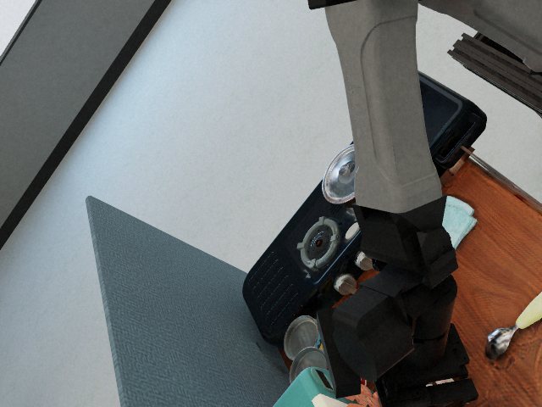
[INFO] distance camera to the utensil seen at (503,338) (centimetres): 70.8
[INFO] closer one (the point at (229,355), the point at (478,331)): point at (478,331)
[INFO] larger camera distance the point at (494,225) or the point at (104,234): point at (104,234)
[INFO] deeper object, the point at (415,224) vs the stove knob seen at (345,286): stove knob seen at (345,286)
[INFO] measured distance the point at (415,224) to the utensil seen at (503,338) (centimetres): 24.6
